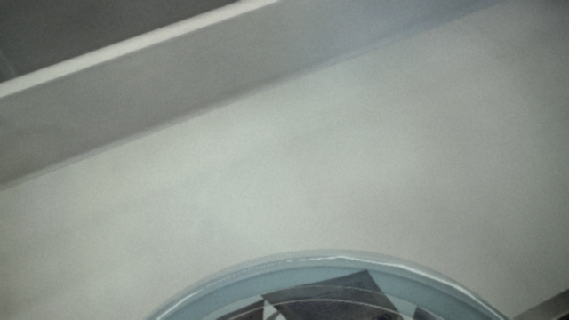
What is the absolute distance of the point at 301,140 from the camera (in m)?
0.620

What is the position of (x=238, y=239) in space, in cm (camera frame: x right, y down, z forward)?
(-4.0, 7.0, 54.5)

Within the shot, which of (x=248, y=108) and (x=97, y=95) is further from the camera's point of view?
(x=248, y=108)

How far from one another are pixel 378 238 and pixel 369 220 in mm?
20

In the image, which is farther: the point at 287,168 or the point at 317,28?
the point at 317,28

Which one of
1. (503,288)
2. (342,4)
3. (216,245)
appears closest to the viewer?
(503,288)

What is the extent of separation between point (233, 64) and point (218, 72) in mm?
18

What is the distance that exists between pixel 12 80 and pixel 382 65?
0.379m

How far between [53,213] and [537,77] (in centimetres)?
50.6

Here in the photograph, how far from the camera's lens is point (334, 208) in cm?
55.8

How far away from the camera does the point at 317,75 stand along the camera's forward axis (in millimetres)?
685

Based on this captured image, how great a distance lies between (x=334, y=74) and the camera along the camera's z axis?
68.3cm

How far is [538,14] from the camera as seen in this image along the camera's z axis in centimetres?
72.0

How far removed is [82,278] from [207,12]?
0.917 feet

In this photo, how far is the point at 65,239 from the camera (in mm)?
564

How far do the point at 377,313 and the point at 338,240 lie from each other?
248 millimetres

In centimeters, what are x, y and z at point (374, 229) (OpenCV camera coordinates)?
(7.8, 6.1, 53.8)

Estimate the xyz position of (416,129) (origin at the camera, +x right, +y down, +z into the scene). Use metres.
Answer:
(0.131, -0.030, 0.615)

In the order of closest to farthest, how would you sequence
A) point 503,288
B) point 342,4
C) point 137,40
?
point 503,288 → point 137,40 → point 342,4

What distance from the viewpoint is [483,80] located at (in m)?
0.653

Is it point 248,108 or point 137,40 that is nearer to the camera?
point 137,40

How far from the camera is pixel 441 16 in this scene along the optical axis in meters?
0.717

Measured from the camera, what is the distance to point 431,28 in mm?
722
